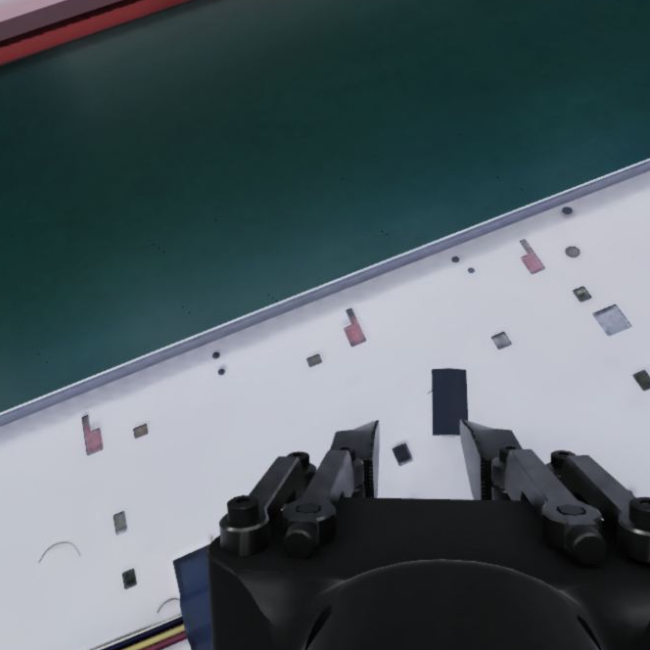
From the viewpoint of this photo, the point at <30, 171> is fifty-four centimetres away.
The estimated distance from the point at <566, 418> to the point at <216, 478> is fifteen centimetres.
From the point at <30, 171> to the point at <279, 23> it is twenty-eight centimetres.
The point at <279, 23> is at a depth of sixty-two centimetres.
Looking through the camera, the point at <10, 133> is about fifty-eight centimetres away.
